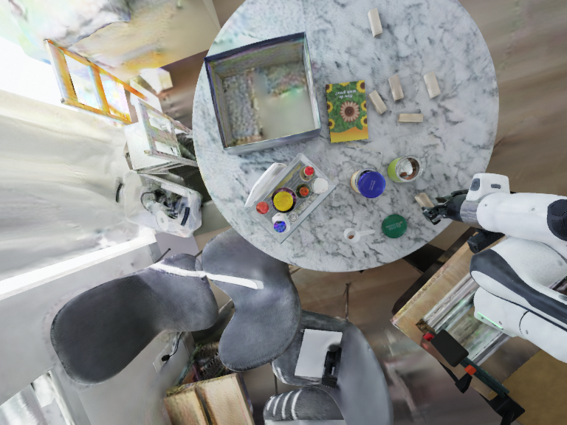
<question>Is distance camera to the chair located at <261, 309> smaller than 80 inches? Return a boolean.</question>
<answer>true</answer>
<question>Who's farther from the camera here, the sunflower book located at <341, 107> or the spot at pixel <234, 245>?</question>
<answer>spot at pixel <234, 245></answer>
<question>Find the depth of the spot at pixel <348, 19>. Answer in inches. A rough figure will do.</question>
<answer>26</answer>
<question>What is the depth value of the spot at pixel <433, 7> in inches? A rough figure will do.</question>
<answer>25</answer>
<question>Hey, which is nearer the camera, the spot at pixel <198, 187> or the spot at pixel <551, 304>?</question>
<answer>spot at pixel <551, 304></answer>
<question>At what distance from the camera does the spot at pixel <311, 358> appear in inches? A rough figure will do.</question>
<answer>44</answer>
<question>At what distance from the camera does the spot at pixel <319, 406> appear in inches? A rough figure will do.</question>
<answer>46</answer>
